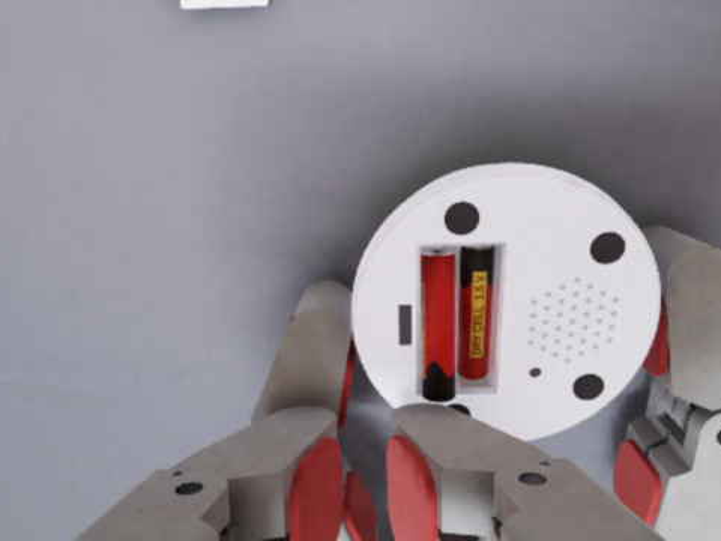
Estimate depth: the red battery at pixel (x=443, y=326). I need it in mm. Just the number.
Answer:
182
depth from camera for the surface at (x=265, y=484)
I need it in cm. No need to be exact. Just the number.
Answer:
15
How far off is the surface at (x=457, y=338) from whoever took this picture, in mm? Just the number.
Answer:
195
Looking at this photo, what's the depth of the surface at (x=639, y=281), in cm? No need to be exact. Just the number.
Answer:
18
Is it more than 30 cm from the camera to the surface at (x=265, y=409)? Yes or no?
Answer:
No
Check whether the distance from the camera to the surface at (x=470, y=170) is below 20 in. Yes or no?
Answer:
Yes
